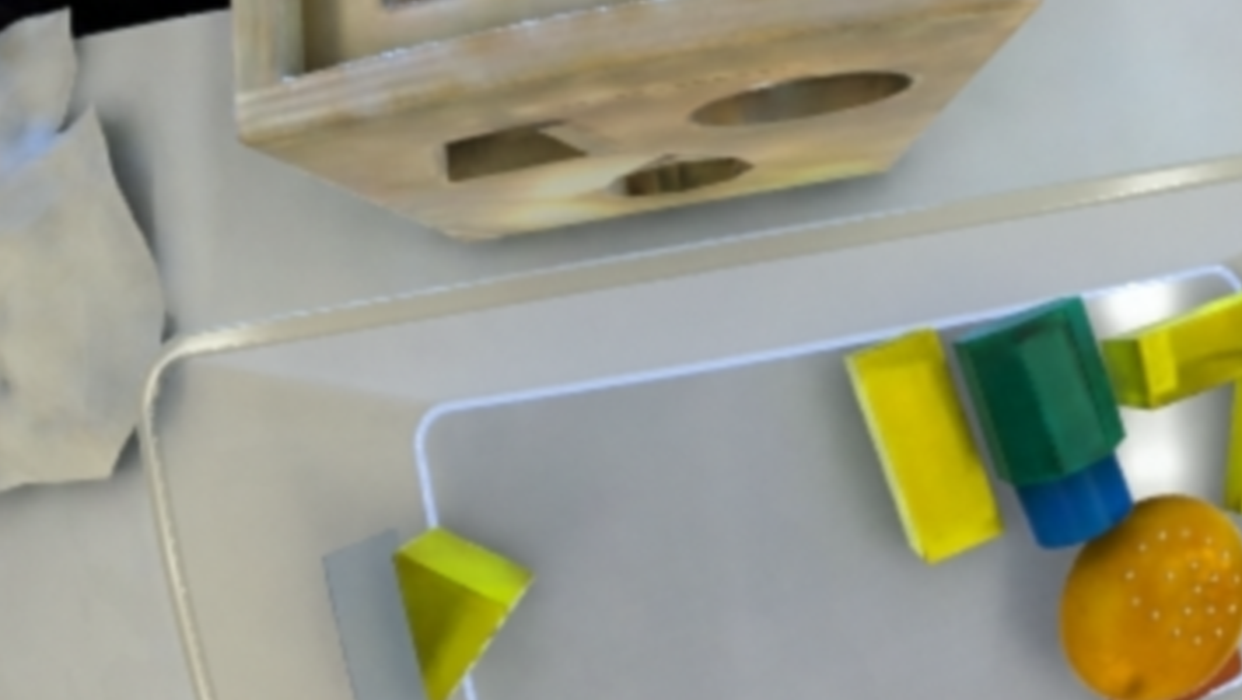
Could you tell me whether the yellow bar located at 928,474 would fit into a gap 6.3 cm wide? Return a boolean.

true

